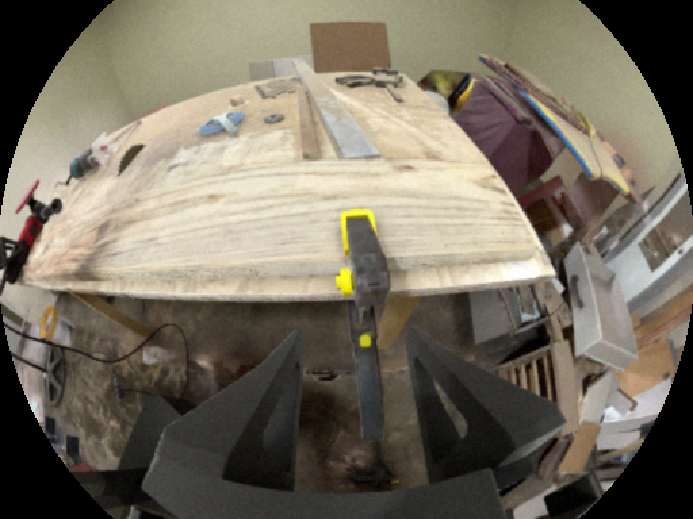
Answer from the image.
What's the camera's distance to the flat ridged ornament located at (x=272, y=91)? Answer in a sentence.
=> From the look of it, the flat ridged ornament located at (x=272, y=91) is 0.516 meters from the camera.
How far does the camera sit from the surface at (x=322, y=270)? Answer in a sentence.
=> The distance between the camera and the surface at (x=322, y=270) comes out to 0.198 meters.
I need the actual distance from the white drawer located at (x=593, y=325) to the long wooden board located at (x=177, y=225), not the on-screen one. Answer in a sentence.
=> The distance separating the white drawer located at (x=593, y=325) and the long wooden board located at (x=177, y=225) is roughly 1.171 meters.
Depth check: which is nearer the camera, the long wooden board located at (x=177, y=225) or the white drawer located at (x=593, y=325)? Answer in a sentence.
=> Of the long wooden board located at (x=177, y=225) and the white drawer located at (x=593, y=325), the one in front from the camera's view is the long wooden board.
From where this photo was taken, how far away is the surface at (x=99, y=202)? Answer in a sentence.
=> Along the camera's viewing axis, the surface at (x=99, y=202) is 0.303 meters out.
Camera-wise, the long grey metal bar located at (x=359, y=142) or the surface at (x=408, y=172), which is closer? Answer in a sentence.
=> Checking the long grey metal bar located at (x=359, y=142) against the surface at (x=408, y=172), the one with less depth is the surface at (x=408, y=172).
